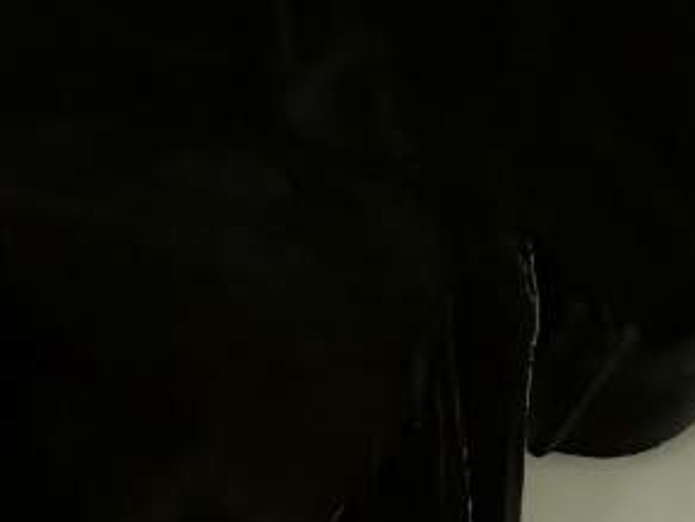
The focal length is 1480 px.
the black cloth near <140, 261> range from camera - 0.521 meters
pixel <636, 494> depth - 0.666 meters
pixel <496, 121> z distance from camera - 0.596 meters
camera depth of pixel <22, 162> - 0.531 meters
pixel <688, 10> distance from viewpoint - 0.649 meters
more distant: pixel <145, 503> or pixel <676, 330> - Pixel <676, 330>
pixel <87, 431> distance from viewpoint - 0.500 meters
